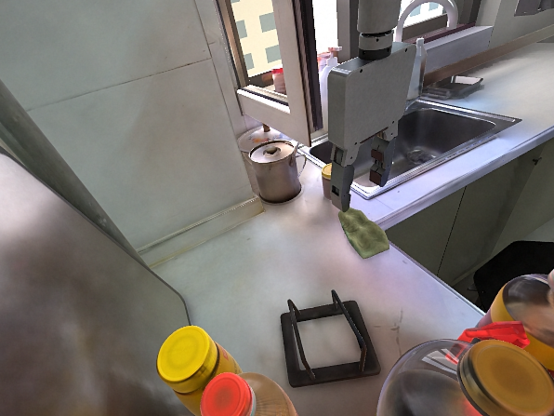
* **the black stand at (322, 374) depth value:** 395 mm
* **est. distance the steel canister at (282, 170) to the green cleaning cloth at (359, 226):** 250 mm
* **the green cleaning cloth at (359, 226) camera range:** 615 mm
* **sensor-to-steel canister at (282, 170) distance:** 704 mm
